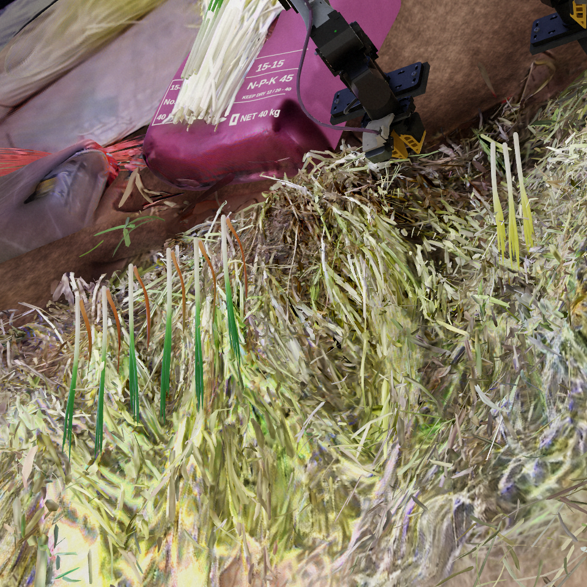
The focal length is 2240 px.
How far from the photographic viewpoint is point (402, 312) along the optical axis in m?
3.885

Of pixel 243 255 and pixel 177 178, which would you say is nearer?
pixel 243 255

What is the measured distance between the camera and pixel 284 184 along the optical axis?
169.49 inches

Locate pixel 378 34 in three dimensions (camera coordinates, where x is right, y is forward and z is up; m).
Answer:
(0.177, 4.656, 0.538)

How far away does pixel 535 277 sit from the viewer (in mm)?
3710

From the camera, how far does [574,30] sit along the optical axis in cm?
412.1

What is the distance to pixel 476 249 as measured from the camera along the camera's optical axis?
3966mm

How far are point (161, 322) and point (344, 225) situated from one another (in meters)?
0.408

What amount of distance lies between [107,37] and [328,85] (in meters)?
1.006

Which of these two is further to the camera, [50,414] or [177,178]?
[177,178]

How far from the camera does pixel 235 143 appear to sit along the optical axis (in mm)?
4471

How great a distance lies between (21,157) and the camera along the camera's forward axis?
16.929ft

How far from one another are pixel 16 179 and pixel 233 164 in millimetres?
635

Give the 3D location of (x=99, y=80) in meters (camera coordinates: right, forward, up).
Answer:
(-0.451, 5.226, 0.497)

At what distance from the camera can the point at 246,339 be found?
3965 mm

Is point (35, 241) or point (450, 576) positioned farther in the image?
point (35, 241)

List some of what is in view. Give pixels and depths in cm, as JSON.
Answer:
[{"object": "plant stalk", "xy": [512, 228], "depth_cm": 383.2}, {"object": "translucent plastic bag", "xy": [55, 195], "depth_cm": 479.0}]

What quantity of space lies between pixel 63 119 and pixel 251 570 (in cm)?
173.4
